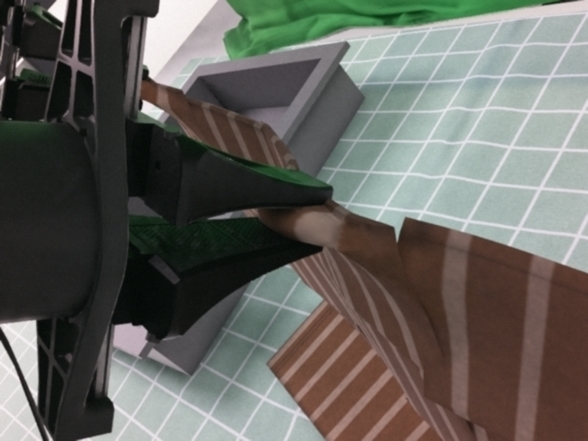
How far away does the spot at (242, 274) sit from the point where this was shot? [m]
0.235 metres
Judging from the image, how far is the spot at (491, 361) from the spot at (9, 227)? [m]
0.163 metres
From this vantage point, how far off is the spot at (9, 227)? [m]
0.177 metres
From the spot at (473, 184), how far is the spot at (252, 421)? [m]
0.264 metres
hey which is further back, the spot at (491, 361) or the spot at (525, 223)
the spot at (525, 223)
